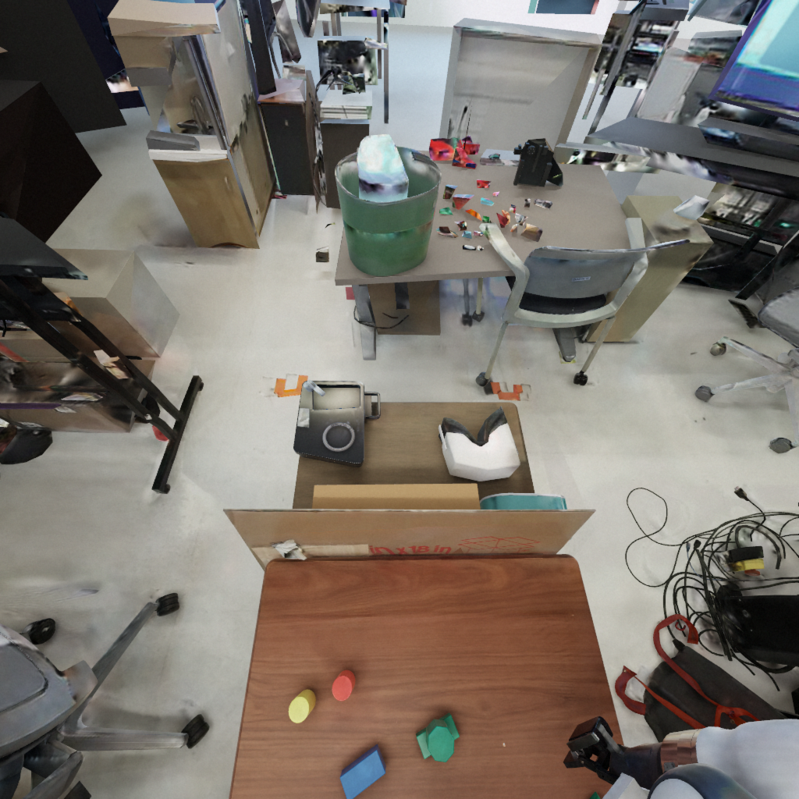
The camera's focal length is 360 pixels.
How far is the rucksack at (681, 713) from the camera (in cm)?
113.2
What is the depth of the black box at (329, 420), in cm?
94.2
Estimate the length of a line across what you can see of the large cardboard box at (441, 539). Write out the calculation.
Physical span ≈ 60.2 cm
Edge pixels: (243, 539), (568, 539)
Span in pixels = 568 - 243 = 325 px
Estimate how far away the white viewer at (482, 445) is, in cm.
87.8
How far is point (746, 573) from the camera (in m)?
1.353
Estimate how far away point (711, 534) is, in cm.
143.9
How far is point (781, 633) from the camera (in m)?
1.106
